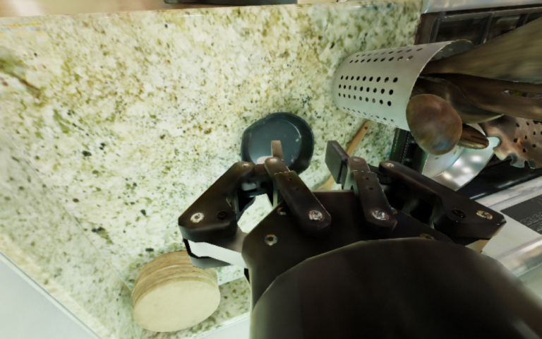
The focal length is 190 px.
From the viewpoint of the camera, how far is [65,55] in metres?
0.265

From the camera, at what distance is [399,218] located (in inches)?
3.28

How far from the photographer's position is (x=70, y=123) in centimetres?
29.9

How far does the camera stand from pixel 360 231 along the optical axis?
0.252 ft

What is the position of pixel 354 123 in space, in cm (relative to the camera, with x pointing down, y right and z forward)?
(-11.0, 19.9, 45.6)

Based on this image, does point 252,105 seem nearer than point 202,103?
No

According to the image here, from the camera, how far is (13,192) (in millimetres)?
271

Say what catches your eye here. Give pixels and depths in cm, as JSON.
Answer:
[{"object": "wooden spoon", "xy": [433, 138], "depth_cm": 21.4}, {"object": "stove grate", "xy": [479, 39], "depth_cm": 43.4}, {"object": "metal utensil holder", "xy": [409, 73], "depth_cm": 24.6}, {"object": "dark slotted wooden turner", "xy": [507, 104], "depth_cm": 22.3}, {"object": "round tan mat", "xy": [178, 274], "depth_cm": 40.9}]

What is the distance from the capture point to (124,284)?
0.456m

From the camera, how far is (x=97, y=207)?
366 millimetres

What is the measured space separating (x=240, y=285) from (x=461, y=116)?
2.000 ft

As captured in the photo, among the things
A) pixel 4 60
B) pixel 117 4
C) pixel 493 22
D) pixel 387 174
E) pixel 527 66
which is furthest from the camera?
pixel 117 4

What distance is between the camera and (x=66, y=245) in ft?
1.092

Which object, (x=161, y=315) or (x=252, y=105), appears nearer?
(x=252, y=105)

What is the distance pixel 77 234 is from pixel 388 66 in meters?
0.606

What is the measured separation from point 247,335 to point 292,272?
0.575 m

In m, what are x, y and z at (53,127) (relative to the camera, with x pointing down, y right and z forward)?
(-0.065, -0.334, 0.295)

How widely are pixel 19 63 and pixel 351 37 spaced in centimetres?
51.5
